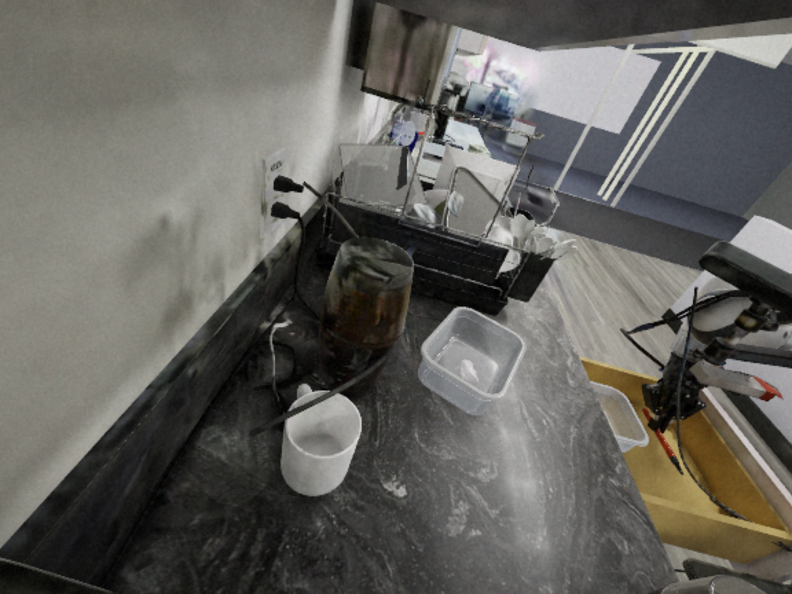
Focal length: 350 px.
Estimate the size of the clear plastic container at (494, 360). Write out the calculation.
True span ≈ 13.7 cm
Edge pixels: (429, 335), (509, 384)
Apparent span = √((509 - 429)² + (384 - 335)²) = 94 px
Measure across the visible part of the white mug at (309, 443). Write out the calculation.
True span ≈ 7.1 cm
Edge pixels: (283, 441), (355, 447)
Apparent span = √((355 - 283)² + (447 - 441)²) = 72 px
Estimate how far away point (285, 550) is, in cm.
33.9
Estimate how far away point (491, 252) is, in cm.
67.4
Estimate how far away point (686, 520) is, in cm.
58.1
